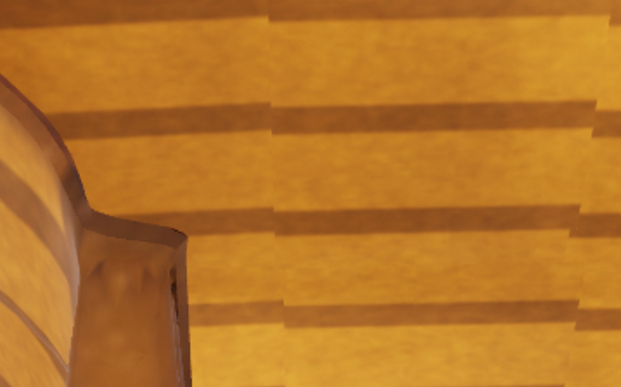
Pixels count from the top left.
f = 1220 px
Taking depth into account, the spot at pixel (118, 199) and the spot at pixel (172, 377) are 13.9 centimetres apart.
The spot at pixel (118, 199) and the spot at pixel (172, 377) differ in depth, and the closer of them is the spot at pixel (172, 377).
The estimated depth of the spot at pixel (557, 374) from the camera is 30.1 centimetres.
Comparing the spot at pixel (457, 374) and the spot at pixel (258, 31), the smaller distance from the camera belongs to the spot at pixel (258, 31).
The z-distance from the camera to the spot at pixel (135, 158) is 26.3 centimetres.
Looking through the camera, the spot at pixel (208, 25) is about 24.9 centimetres away.
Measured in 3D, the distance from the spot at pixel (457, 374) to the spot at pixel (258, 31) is 10.3 centimetres.
